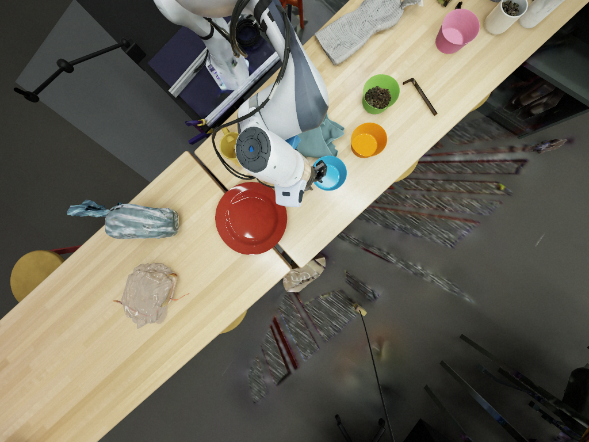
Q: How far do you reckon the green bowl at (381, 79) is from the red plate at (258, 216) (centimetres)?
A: 63.9
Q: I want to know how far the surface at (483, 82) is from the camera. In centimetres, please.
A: 62.9
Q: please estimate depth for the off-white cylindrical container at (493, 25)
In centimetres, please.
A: 61.0
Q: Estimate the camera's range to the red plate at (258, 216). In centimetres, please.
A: 65.5
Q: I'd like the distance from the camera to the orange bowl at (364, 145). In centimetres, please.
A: 64.5
